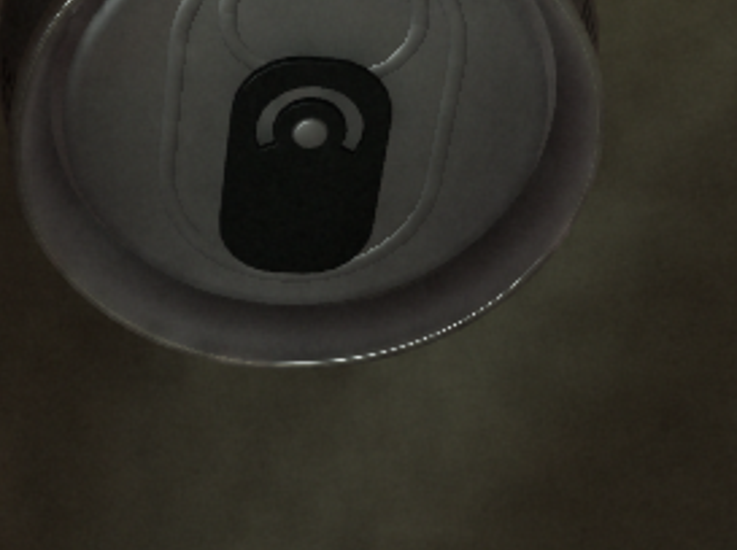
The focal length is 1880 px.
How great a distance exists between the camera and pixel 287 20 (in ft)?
0.54

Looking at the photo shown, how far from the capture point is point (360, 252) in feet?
0.59

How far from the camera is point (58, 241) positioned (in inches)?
6.81

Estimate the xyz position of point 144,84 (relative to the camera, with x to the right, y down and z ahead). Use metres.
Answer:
(-0.020, -0.017, 0.167)

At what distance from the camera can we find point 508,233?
0.18m

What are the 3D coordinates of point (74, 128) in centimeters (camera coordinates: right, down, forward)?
(-2.6, -1.3, 16.9)

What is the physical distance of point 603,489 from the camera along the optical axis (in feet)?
0.76

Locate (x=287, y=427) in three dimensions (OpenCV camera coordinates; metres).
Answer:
(-0.011, 0.020, 0.248)

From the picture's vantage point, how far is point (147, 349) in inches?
9.95

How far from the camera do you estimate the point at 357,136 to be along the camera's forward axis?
0.17 m

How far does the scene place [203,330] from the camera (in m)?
0.18

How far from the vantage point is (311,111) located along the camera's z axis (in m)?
0.17
